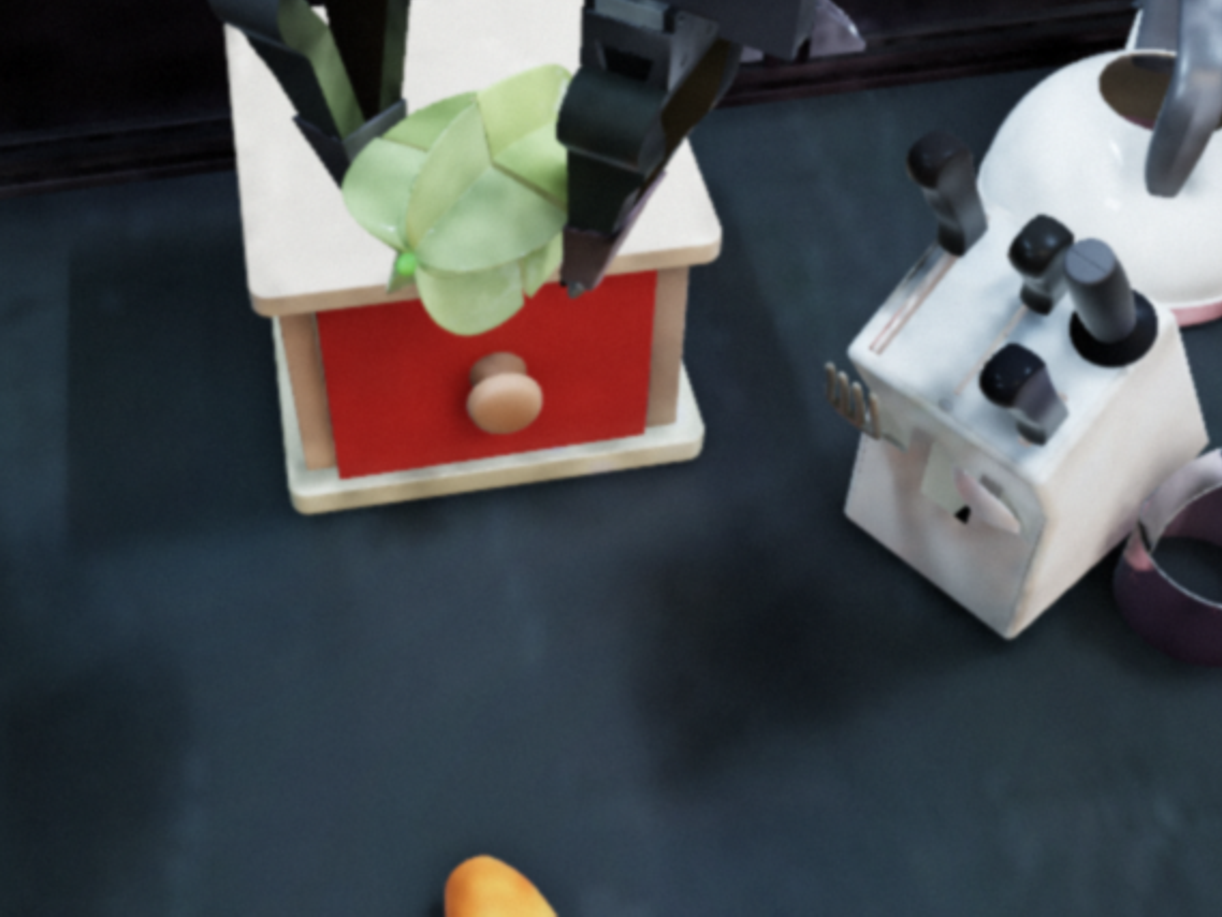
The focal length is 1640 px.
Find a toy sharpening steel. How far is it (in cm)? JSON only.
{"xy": [1111, 303], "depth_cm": 42.6}
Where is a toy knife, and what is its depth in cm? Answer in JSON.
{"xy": [961, 200], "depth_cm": 45.9}
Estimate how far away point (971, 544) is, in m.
0.527
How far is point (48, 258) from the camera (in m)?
0.661
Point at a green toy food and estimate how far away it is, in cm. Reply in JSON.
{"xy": [413, 207], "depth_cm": 35.4}
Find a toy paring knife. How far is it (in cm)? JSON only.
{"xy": [1036, 402], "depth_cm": 43.0}
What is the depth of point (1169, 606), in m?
0.527
